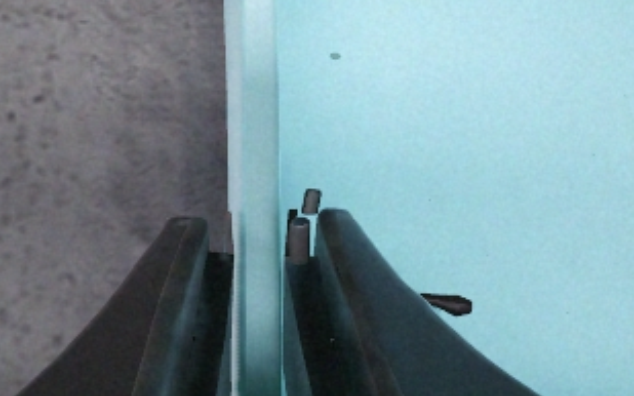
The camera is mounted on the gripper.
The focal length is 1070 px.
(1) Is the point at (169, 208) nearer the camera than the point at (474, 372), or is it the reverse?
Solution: The point at (474, 372) is nearer.
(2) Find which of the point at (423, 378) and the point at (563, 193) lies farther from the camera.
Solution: The point at (563, 193) is farther.
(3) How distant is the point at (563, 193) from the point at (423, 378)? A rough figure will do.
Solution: approx 0.17 metres
